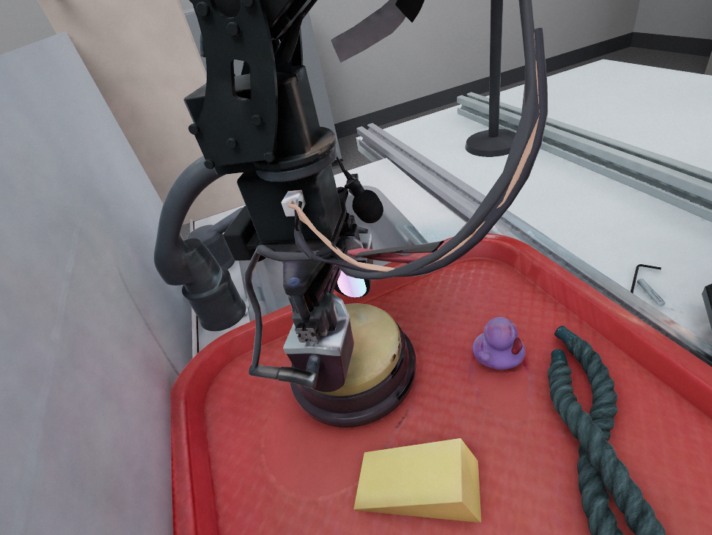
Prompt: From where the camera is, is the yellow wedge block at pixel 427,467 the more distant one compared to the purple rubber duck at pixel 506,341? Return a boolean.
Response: False

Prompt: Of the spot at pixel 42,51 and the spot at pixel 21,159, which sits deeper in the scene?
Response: The spot at pixel 42,51

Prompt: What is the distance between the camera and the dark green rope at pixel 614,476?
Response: About 18.4 cm

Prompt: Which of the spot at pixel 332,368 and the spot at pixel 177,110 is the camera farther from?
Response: The spot at pixel 177,110

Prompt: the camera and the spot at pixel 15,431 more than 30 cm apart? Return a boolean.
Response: False

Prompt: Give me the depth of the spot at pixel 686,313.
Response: About 29.2 cm

